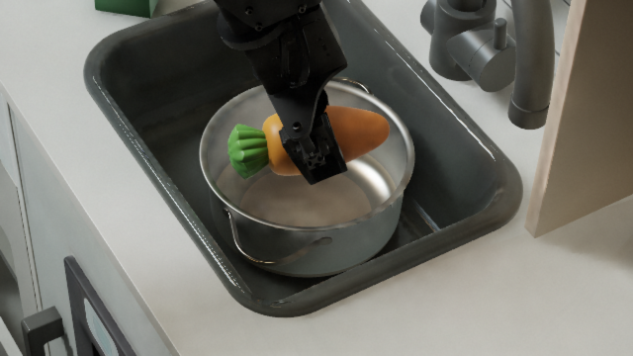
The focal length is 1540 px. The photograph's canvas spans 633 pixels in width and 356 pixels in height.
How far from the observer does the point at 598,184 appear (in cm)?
81.7

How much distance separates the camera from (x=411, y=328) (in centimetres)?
77.6

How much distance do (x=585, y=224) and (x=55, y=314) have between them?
1.265ft

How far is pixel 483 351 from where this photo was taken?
767 millimetres

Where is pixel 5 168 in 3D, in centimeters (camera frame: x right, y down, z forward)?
(-20.8, -0.6, 102.8)

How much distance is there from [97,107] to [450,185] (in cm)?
20.8

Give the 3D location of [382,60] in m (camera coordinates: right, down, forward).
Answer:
(0.040, -0.070, 0.925)

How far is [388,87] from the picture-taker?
925mm

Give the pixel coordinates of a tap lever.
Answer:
(502, 59)

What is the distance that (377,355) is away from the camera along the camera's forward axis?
764 millimetres

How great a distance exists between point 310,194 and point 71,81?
0.15 meters

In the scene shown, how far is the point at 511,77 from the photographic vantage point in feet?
2.90

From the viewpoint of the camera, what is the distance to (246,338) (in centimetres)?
76.9

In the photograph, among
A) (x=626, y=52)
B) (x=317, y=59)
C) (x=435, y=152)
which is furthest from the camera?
(x=435, y=152)

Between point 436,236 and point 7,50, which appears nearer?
point 436,236

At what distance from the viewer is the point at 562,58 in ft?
2.41

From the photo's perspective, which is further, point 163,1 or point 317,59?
point 163,1

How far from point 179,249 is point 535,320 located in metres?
0.19
